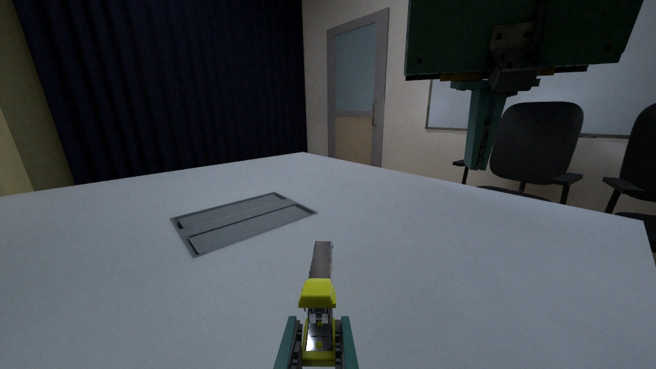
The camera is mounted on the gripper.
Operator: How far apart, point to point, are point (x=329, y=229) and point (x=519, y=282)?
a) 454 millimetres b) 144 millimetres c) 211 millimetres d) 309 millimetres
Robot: a
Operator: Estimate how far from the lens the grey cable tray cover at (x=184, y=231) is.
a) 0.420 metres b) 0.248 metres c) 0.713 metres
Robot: c
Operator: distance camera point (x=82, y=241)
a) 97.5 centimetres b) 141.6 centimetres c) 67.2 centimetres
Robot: c
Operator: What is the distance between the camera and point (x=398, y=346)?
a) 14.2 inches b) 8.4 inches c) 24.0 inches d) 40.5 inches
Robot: a
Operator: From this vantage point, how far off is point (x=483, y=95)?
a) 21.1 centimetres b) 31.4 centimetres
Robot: a
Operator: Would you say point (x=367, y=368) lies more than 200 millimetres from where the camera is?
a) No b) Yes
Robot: b
